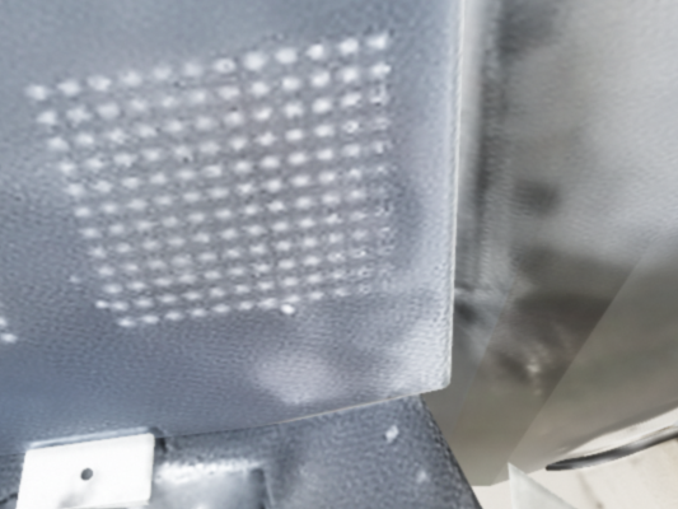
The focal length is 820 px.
Find the distance between the silver bracket near column 57, row 467 and the camera. I need it in centimetres. Answer: 23.5 cm
What depth does the camera see pixel column 308, row 182 at, in centimetres? Answer: 18.2 cm
Pick the farther one: pixel column 121, row 298 or pixel column 635, row 121. Answer: pixel column 635, row 121
Give me the range from the camera to pixel column 420, row 236. I need it in centimetres. Answer: 19.8 cm
